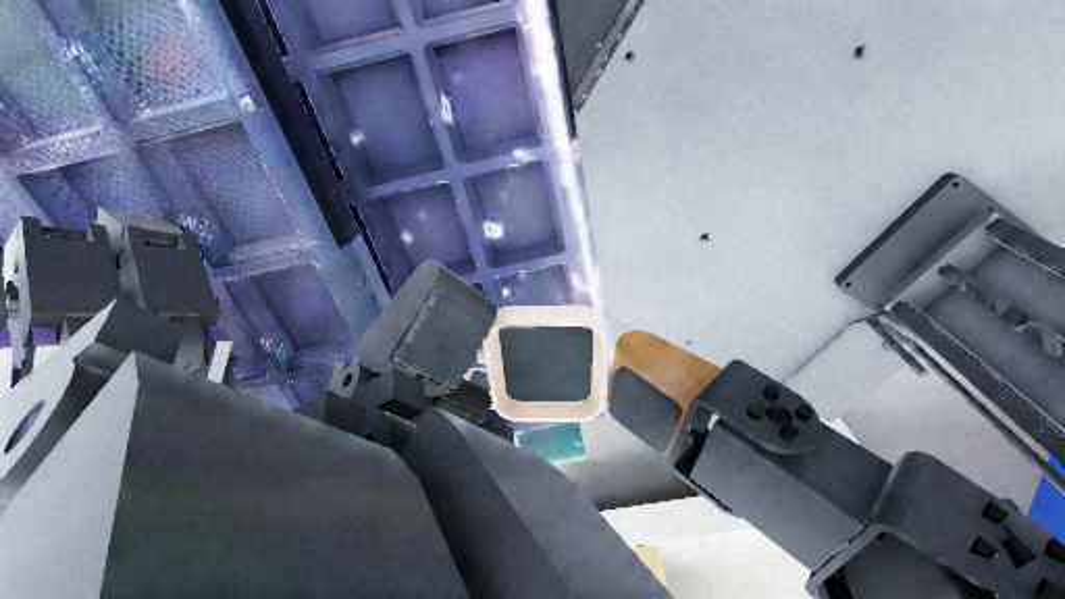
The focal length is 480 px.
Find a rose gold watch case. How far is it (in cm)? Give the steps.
Location: (570, 344)
Edge pixels: (478, 363), (606, 363)
Apparent span = 606 - 478 = 128 px
Real span ~ 4.0 cm
Depth = focal length * real span / apparent span = 480 * 4.0 / 128 = 15.0 cm
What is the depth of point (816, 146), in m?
0.522
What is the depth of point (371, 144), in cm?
31.3
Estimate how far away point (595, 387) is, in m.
0.162
